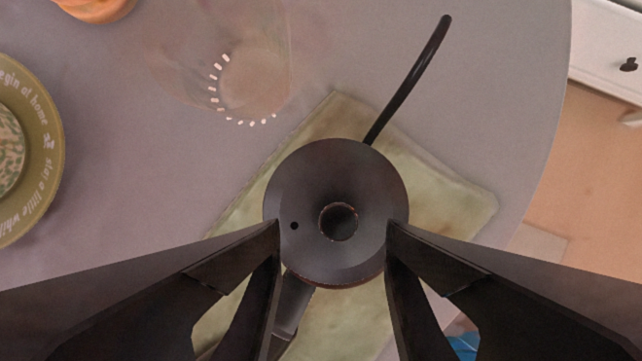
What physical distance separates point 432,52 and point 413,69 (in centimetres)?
1.1

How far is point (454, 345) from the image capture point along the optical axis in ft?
2.668

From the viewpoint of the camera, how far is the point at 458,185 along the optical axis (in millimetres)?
216

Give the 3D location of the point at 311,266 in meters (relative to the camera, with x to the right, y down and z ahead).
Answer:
(-0.004, 0.042, 0.132)

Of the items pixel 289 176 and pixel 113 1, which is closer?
pixel 289 176

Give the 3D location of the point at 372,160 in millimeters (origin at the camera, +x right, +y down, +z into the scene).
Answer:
(26, -10, 129)

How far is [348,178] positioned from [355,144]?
0.018 metres

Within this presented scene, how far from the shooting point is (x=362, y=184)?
0.418 ft

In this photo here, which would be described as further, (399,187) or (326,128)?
(326,128)

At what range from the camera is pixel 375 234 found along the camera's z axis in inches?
5.09

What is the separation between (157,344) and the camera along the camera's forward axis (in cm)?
3.5

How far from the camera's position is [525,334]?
0.032 m

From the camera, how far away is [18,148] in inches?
8.38

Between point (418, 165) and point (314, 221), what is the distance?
0.127 meters

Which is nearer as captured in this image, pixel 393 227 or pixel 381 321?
pixel 393 227

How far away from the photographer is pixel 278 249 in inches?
3.57
